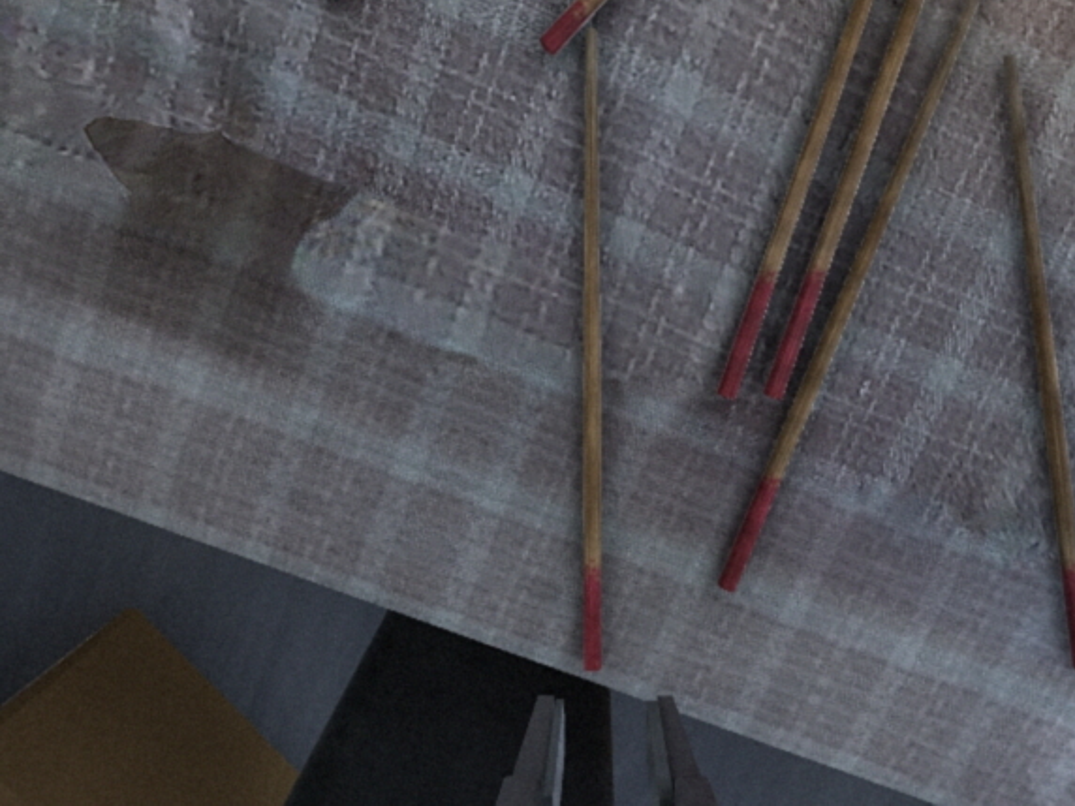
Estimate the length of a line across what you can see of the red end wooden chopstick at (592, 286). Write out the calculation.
Physical size ≈ 22.2 cm
Edges: (592, 28), (592, 670)
Size in pixels = 670 - 28 = 642 px
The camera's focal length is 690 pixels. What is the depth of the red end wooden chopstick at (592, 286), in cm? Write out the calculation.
Depth = focal length · physical size / size in pixels = 690 · 22.2 / 642 = 23.9 cm
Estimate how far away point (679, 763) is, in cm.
14.8
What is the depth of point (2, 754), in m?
0.80
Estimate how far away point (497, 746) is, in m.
0.36
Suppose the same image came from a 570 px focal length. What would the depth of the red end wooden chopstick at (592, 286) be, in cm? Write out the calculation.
Depth = focal length · physical size / size in pixels = 570 · 22.2 / 642 = 19.7 cm
